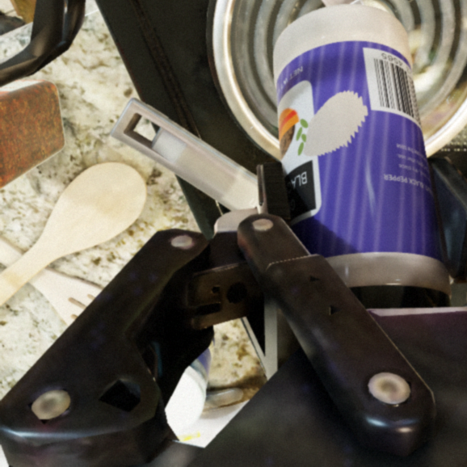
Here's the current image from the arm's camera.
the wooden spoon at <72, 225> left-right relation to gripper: Left.
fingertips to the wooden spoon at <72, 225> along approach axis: 239 millimeters.
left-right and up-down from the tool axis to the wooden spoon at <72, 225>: Left 180 millimeters and down 146 millimeters.
